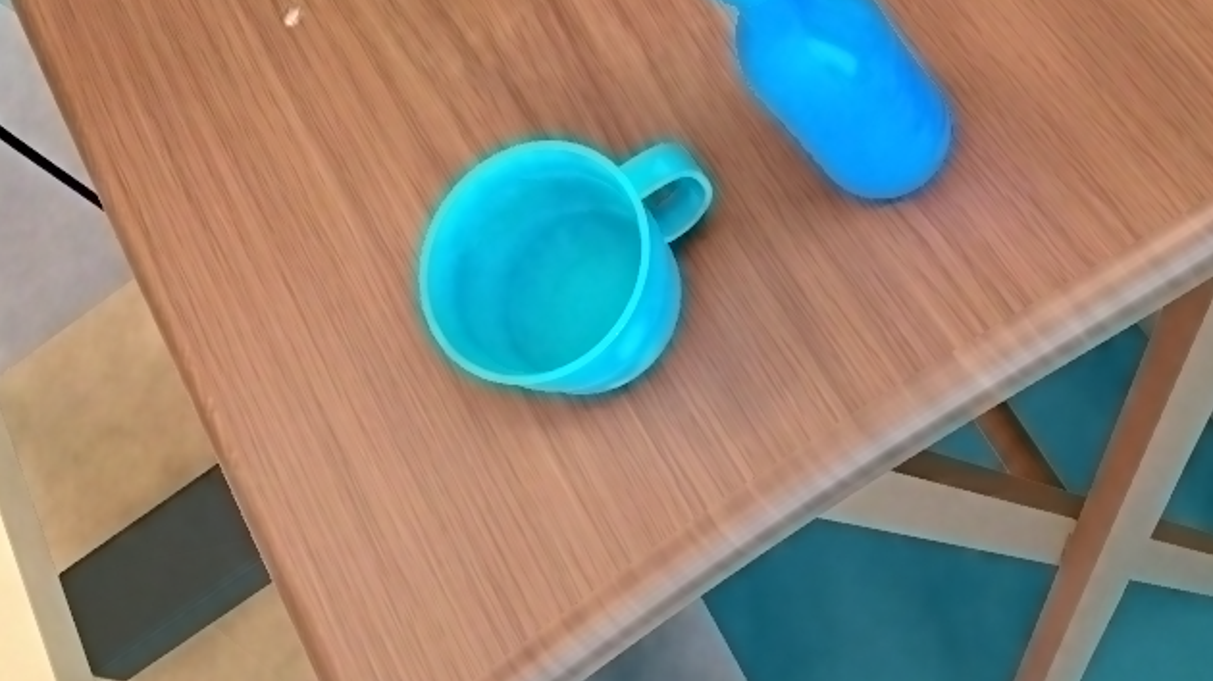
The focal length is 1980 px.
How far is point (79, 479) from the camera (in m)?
1.24
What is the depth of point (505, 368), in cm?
45.5
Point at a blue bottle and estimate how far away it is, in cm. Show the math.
Pixel: (877, 151)
Opposite edges: (759, 99), (881, 11)
Apparent size = sqrt((881 - 759)^2 + (99 - 11)^2) = 150 px
True size: about 3.1 cm
Depth = focal length * true size / apparent size = 1980 * 3.1 / 150 = 40.9 cm
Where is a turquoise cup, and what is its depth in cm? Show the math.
Pixel: (530, 279)
Opposite edges: (420, 264), (677, 269)
Apparent size = sqrt((677 - 420)^2 + (269 - 264)^2) = 257 px
True size: about 6.1 cm
Depth = focal length * true size / apparent size = 1980 * 6.1 / 257 = 47.0 cm
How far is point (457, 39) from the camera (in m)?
0.54
